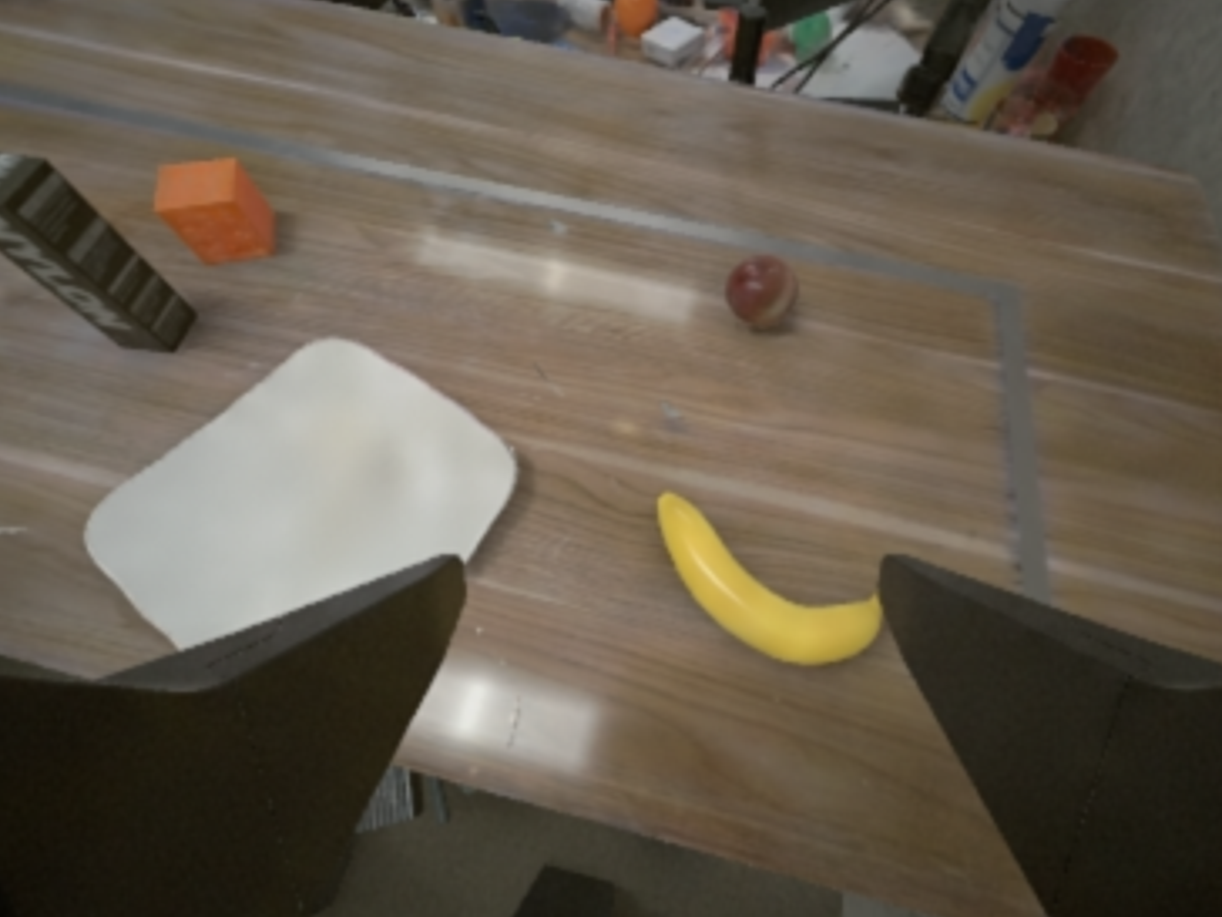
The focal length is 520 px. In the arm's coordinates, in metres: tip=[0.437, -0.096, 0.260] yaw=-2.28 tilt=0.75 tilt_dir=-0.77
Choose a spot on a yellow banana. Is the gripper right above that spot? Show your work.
Yellow banana: at (837, 623)
Spot straight below the gripper: (644, 674)
Error right in the picture ~ 0.114 m
Error up in the picture ~ 0.027 m
Picture right, in the arm's axes = (cos(yaw), sin(yaw)) = (cos(-2.28), sin(-2.28)) = (-0.651, -0.759)
Picture up, in the arm's axes = (-sin(yaw), cos(yaw)) = (0.759, -0.651)
Move = error right * picture right + error up * picture up = 0.114 * (-0.651, -0.759) + 0.027 * (0.759, -0.651) = (-0.054, -0.104) m
New position = tip + move = (0.437, -0.096) + (-0.054, -0.104) = (0.383, -0.200) m
Distance to move = sqrt((-0.054)**2 + (-0.104)**2) = 0.117 m
Lined up (within 0.02 m)? 0.117 >= 0.02, so no
